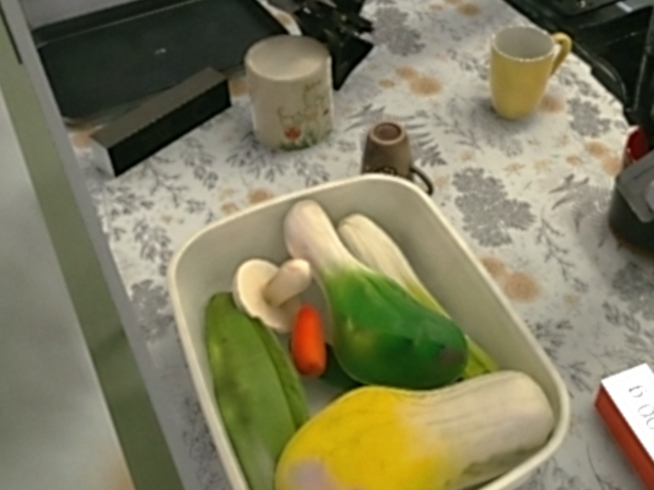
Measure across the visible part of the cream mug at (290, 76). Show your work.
Real size ≈ 14.8 cm
Opposite edges: (285, 34), (300, 150)
Size in pixels = √((300 - 285)² + (150 - 34)²) = 117 px
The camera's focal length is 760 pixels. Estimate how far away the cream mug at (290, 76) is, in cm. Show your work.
Depth = focal length · real size / size in pixels = 760 · 14.8 / 117 = 96.1 cm
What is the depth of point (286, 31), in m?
1.136
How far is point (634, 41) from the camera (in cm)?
60.4
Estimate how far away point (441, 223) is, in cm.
76.9
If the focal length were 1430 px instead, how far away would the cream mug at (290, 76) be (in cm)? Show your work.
Depth = focal length · real size / size in pixels = 1430 · 14.8 / 117 = 180.9 cm
